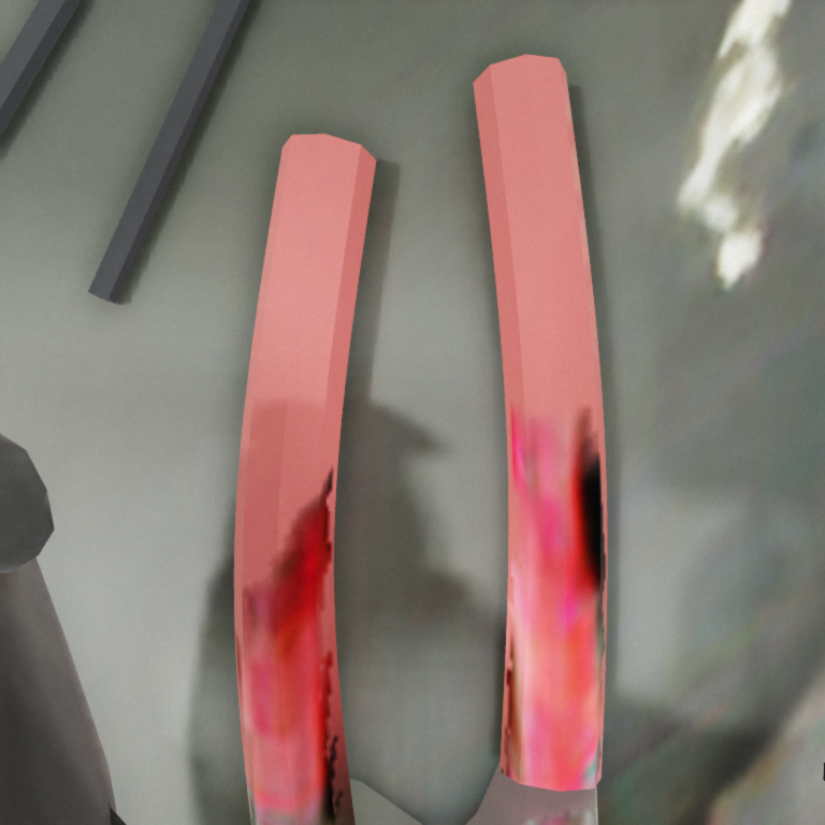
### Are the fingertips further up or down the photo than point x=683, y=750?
up

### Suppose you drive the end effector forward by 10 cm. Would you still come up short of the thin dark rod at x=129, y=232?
no

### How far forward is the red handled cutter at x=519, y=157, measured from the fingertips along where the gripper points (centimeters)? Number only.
5.1

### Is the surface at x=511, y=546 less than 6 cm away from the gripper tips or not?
yes

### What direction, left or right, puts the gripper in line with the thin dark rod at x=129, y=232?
left

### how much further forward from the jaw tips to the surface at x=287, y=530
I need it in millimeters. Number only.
14

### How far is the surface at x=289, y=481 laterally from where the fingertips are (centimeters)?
2.2 left

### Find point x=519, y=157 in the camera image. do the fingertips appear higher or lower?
lower

